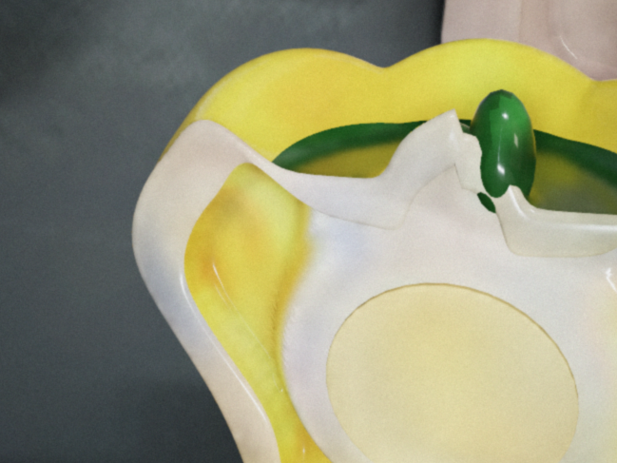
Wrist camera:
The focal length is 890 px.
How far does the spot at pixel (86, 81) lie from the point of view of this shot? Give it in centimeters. 17.5 centimeters
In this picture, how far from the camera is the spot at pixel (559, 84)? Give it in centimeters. 6.4 centimeters
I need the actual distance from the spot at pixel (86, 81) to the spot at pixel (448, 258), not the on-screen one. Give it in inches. 5.1 inches
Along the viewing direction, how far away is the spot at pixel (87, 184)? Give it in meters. 0.184 meters
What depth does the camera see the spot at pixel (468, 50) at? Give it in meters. 0.067 meters
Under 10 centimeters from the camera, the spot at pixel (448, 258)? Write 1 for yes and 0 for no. 1
